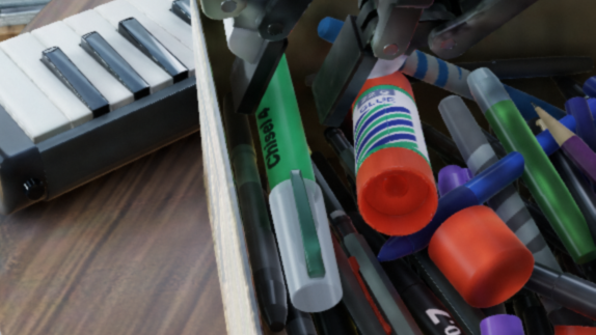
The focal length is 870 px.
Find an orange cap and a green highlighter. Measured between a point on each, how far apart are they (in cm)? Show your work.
Orange cap: pixel (470, 260), depth ≈ 27.3 cm
Green highlighter: pixel (278, 139), depth ≈ 30.8 cm
Gap across the image ≈ 6.8 cm
Depth gap = 30.8 - 27.3 = 3.5 cm
Total distance = √(gap across the image² + depth gap²) = √(6.8² + 3.5²) = 7.6 cm
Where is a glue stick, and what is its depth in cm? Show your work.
Location: (390, 186)
Opposite edges: (355, 163), (426, 147)
Size in pixels = √((426 - 355)² + (163 - 147)²) = 73 px
Physical size ≈ 2.6 cm
Depth = focal length · physical size / size in pixels = 870 · 2.6 / 73 = 31.0 cm
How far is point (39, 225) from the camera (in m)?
0.40
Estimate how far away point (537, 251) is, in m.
0.31
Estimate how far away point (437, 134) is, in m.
0.38
